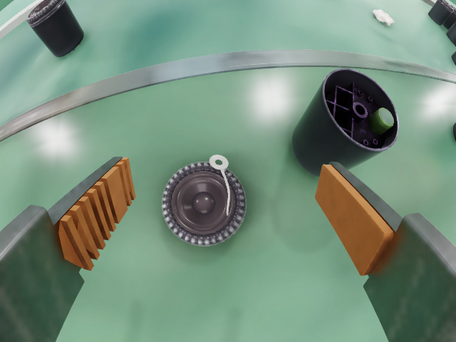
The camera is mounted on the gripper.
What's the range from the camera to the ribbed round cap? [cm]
15.1cm
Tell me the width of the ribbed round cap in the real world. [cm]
5.9cm
